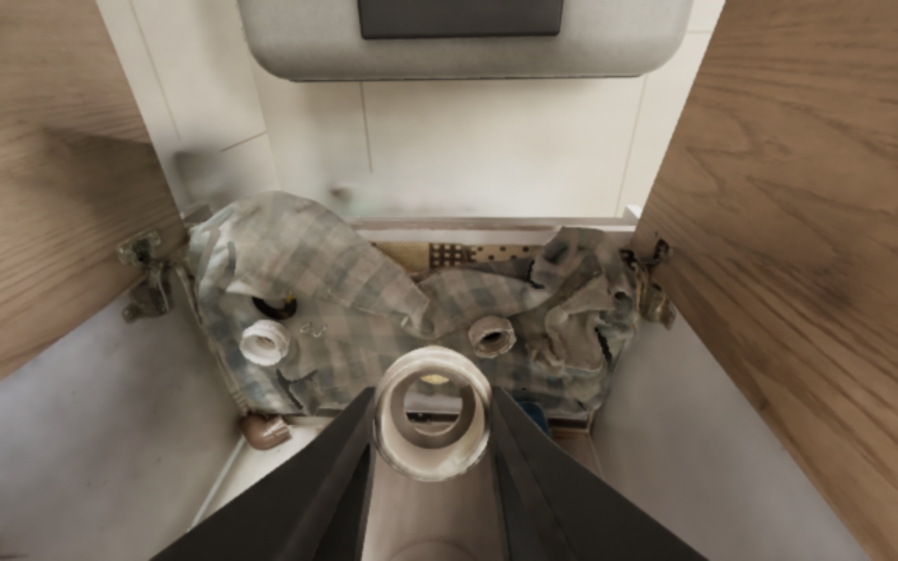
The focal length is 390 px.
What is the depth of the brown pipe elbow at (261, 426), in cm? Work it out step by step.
True span ≈ 5.6 cm
Edges: (254, 412), (272, 448)
Span in the image = √((272 - 254)² + (448 - 412)²) = 40 px
Depth = focal length · true span / span in the image = 390 · 5.6 / 40 = 54.6 cm
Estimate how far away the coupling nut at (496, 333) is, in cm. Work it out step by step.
True span ≈ 4.6 cm
Edges: (471, 344), (511, 328)
Span in the image = √((511 - 471)² + (344 - 328)²) = 43 px
Depth = focal length · true span / span in the image = 390 · 4.6 / 43 = 41.7 cm
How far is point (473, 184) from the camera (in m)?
0.67
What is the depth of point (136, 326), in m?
0.37
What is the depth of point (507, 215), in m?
0.70
